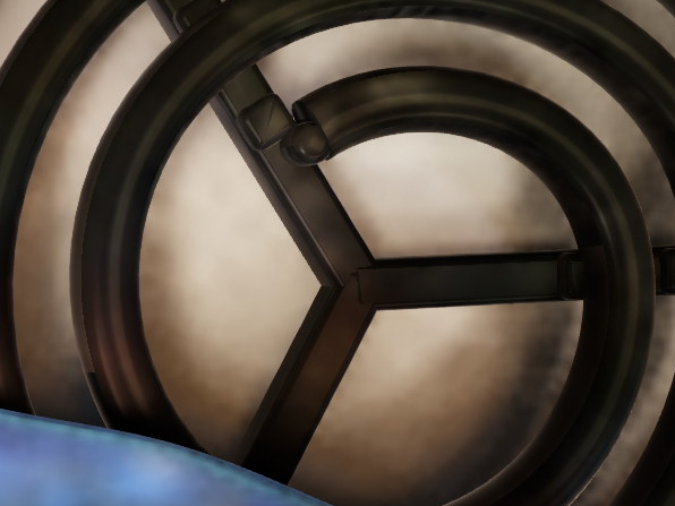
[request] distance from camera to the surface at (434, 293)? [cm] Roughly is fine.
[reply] 16 centimeters
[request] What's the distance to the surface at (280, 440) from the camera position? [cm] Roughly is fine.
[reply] 16 centimeters
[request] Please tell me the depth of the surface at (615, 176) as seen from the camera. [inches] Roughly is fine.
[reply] 6 inches
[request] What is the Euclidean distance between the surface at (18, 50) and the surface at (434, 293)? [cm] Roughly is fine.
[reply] 5 centimeters
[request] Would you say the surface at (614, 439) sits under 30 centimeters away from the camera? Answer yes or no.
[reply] yes
